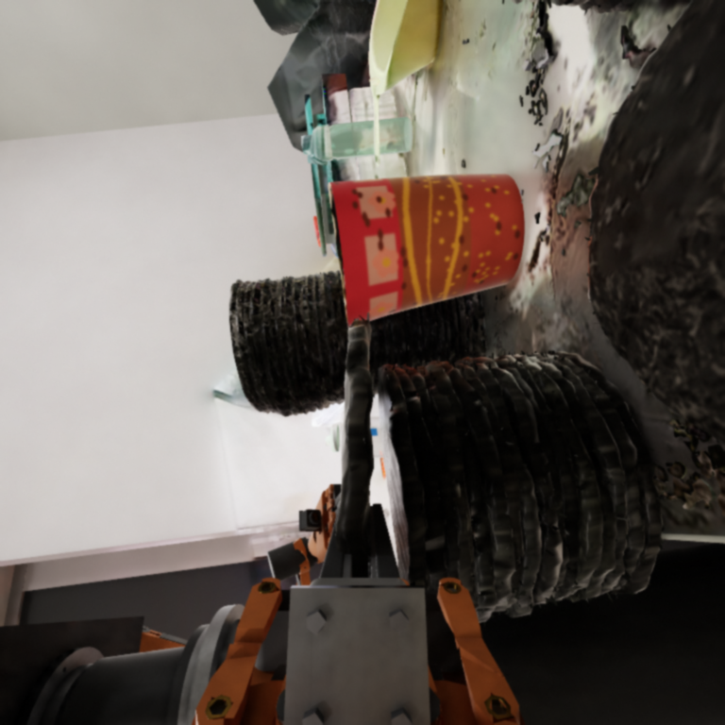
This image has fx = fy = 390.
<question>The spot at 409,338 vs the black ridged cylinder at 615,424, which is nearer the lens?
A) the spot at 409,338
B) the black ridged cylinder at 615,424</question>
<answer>B</answer>
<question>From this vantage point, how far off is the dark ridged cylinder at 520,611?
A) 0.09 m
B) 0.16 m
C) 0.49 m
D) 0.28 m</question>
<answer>D</answer>
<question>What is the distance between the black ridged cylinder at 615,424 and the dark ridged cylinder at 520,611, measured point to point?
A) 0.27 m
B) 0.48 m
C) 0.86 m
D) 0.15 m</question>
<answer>D</answer>
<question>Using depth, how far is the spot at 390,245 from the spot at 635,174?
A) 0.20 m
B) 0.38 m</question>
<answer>A</answer>
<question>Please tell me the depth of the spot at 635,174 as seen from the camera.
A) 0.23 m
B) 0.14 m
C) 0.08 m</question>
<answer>A</answer>
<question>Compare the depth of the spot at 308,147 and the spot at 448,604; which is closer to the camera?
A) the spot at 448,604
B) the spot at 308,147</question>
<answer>A</answer>
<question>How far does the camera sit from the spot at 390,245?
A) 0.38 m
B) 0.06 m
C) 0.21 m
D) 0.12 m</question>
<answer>A</answer>
